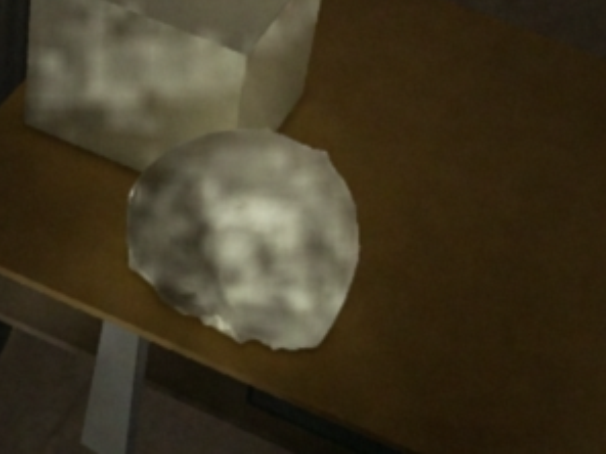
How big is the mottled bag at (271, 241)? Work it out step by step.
True size ≈ 25.5 cm
Endpoints: (139, 176), (352, 282)
Apparent size = √((352 - 139)² + (282 - 176)²) = 238 px
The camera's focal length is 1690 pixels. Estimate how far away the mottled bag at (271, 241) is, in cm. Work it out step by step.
Distance from the camera = focal length · true size / apparent size = 1690 · 25.5 / 238 = 181.1 cm
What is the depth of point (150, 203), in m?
1.801
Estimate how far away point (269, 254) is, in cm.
173.7
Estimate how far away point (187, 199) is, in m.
1.767
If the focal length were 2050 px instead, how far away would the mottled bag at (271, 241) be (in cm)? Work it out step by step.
Distance from the camera = focal length · true size / apparent size = 2050 · 25.5 / 238 = 219.6 cm
